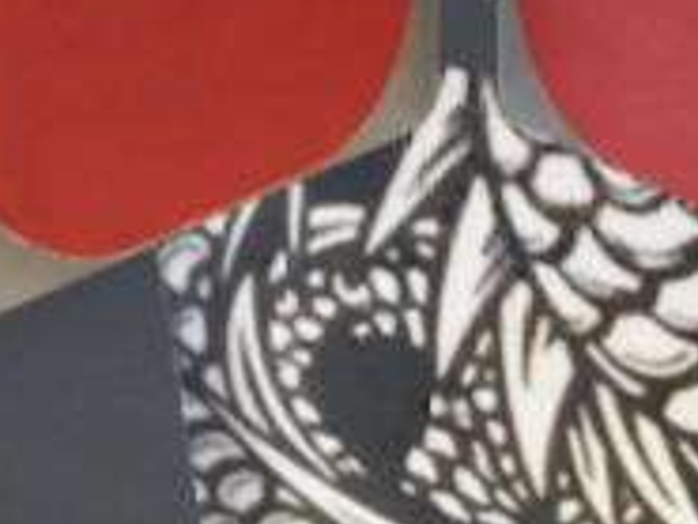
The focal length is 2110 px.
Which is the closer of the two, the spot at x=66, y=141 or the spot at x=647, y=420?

the spot at x=66, y=141

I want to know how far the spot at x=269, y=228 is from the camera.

around 27cm

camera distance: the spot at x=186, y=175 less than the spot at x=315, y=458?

yes

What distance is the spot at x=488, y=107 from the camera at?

around 25cm

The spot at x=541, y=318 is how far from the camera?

around 26cm

